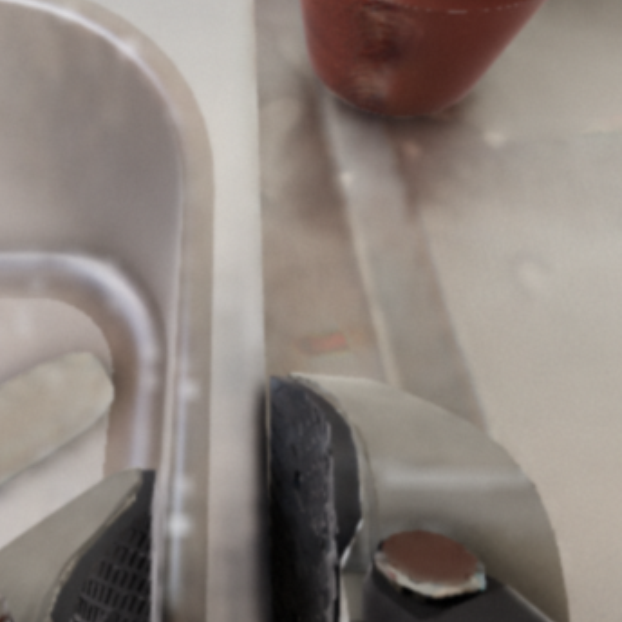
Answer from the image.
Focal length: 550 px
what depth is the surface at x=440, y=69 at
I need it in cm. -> 19.6 centimetres.
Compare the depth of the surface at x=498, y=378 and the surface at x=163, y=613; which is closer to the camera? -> The surface at x=163, y=613.
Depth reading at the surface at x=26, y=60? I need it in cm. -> 11.2 centimetres.
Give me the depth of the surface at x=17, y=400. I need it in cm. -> 15.6 centimetres.
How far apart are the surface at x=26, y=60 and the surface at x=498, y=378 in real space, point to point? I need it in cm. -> 16.5 centimetres.
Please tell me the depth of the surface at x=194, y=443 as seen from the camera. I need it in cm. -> 7.3 centimetres.
